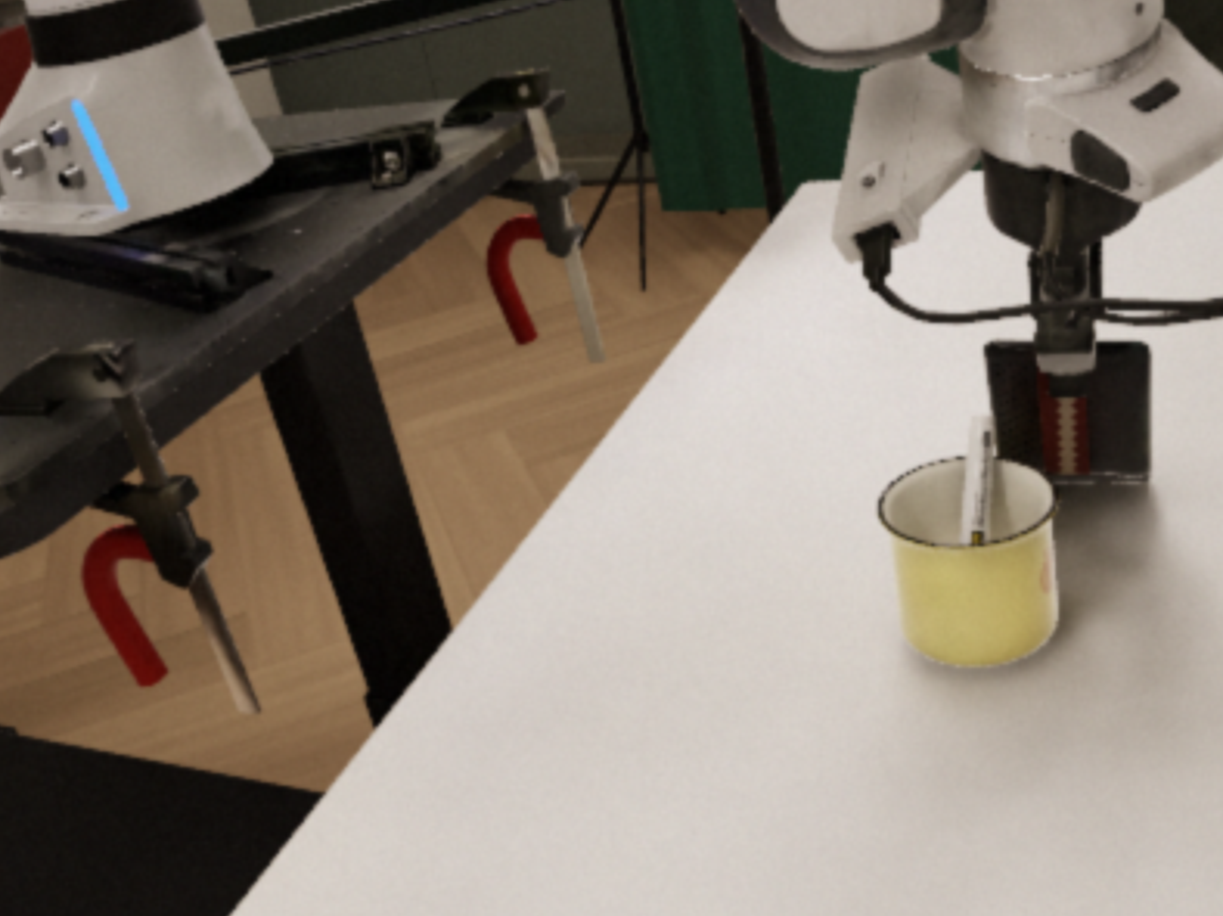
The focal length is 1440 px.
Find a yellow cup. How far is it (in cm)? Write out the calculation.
Pixel: (985, 610)
Edges: (890, 562), (1055, 562)
Apparent span = 1055 - 890 = 165 px
Actual span ≈ 8.7 cm
Depth = focal length * actual span / apparent span = 1440 * 8.7 / 165 = 75.9 cm
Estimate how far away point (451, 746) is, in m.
0.850
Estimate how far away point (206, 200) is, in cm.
98.8
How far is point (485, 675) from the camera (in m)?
0.905
